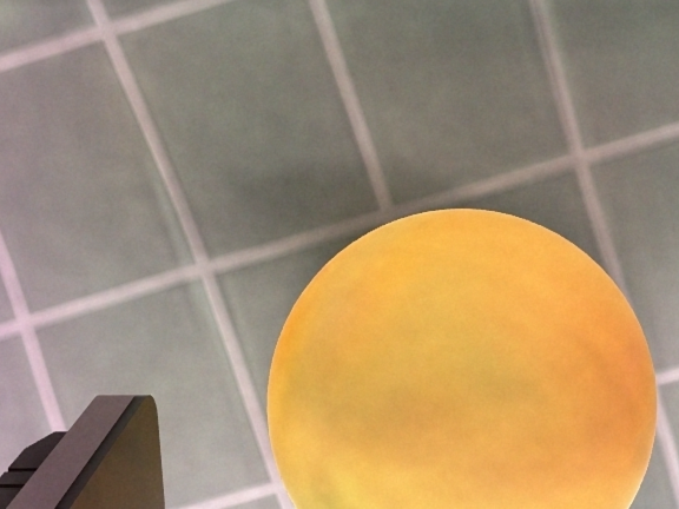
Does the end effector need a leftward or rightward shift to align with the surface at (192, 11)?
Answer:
Left.
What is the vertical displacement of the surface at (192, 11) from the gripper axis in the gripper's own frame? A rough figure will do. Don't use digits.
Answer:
Up: six centimetres.
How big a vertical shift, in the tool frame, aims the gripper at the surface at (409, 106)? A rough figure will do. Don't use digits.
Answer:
Up: four centimetres.
